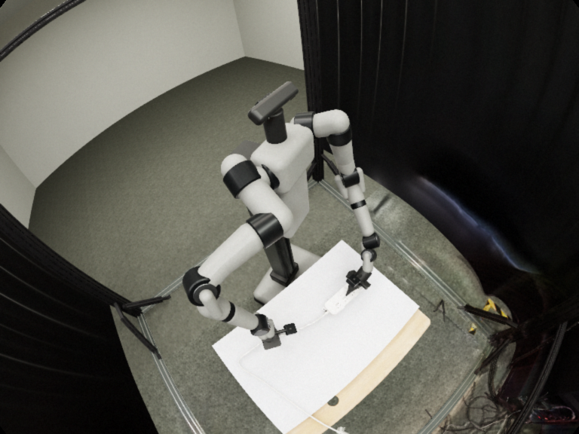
Question: Work out how far the white power strip @ <335, 309> is from the camera's viewpoint. (in metres) Leave out the unit.
Answer: 0.980

Question: Of the spot at pixel <272, 213> and the spot at pixel <192, 368>, which has the smaller depth?
Answer: spot at pixel <272, 213>

Question: Looking at this photo, what's the depth of the spot at pixel <433, 203> (metres)? Leave out the unit.
Answer: 1.817

Question: Work out how far the spot at pixel <314, 342> is from the camera's viewpoint. (in metres) Leave out the unit.
Answer: 0.934

Question: Judge whether the spot at pixel <300, 16> lies more than 0.8 metres away from the camera.
Answer: yes

Question: How far into the scene is the spot at pixel <471, 86>, counting from the camera (metres)? Leave out the unit.
Answer: 1.038

Question: Camera distance of the spot at pixel <534, 294> (metres)? Leave out the unit.
Answer: 1.090

Question: Measure how far the white power strip @ <335, 309> and the spot at pixel <314, 342> are from each other. (in metres) Leave out the unit.
Answer: 0.168

